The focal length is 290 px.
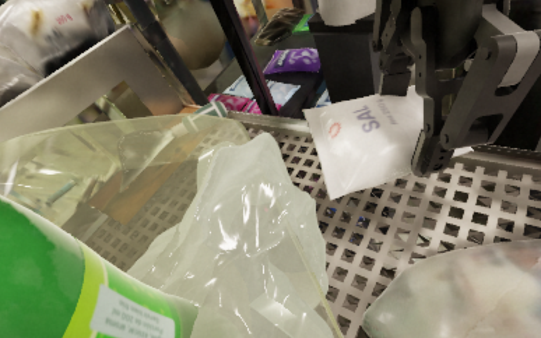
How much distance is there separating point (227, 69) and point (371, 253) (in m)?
1.318

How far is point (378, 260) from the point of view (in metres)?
0.291

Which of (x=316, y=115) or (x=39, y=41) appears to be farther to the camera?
(x=39, y=41)

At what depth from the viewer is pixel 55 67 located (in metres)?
0.514

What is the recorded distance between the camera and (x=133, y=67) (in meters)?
0.558

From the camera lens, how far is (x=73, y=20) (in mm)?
509

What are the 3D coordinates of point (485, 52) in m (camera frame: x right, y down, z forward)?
(0.085, -0.046, 0.106)

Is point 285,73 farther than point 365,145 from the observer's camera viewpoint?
Yes

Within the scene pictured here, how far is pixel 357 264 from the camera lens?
11.68 inches

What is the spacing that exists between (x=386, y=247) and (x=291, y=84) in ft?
3.125

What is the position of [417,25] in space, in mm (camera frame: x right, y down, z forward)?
(77, -74, 144)

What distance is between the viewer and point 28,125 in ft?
1.505

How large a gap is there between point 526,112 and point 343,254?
1174 millimetres

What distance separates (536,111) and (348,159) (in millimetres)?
1234

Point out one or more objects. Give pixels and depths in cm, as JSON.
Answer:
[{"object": "purple bag", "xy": [287, 56], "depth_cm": 124.5}, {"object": "small white salt bag", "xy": [387, 131], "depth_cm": 19.8}]

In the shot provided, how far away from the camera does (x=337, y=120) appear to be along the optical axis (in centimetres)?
23.4

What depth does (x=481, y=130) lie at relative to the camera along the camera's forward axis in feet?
0.450

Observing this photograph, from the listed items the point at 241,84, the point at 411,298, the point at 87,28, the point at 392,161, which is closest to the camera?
the point at 392,161
